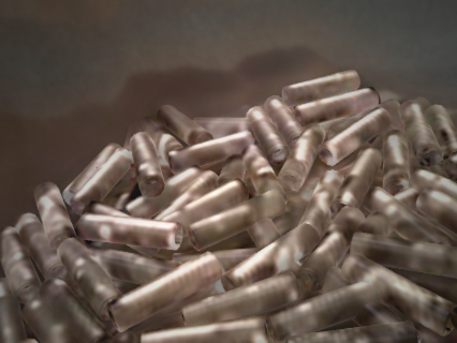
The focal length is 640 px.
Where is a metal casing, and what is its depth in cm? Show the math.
Position in the image: (123, 314)
Opposite edges: (110, 319), (219, 262)
Span in the image = √((219 − 110)² + (319 − 262)²) = 123 px
True span ≈ 3.2 cm
Distance from the camera = focal length × true span ÷ span in the image = 640 × 3.2 ÷ 123 = 16.7 cm
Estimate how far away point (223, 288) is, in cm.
18.7
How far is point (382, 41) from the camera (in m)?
0.30
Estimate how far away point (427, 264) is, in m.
0.17
